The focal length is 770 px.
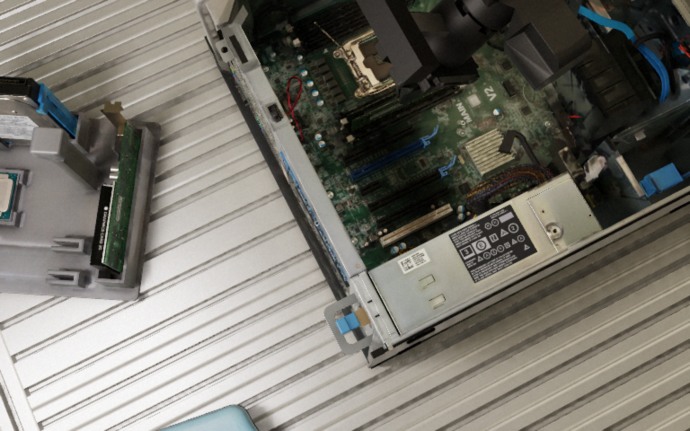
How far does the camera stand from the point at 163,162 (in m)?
0.89

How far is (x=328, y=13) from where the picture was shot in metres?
0.90

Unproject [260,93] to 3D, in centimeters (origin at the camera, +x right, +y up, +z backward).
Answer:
(-8.0, 11.4, -72.2)

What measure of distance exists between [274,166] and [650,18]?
0.43 meters

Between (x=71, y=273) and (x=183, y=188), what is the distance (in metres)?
0.15

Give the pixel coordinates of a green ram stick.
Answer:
(358,121)

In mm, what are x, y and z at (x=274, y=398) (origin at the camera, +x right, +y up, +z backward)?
(-75, -195, -823)

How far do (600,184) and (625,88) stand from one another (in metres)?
0.11

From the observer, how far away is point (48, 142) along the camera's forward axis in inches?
29.27

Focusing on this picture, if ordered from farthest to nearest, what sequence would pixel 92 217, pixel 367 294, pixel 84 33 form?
pixel 84 33
pixel 92 217
pixel 367 294

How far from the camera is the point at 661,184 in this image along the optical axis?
70.7 centimetres

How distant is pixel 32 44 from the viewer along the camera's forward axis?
926mm

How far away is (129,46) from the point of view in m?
0.92

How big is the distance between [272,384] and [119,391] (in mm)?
169

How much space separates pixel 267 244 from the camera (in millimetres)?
864

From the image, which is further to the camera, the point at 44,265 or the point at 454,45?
the point at 44,265

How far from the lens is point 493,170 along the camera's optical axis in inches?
33.81

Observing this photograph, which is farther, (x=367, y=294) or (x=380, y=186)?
(x=380, y=186)
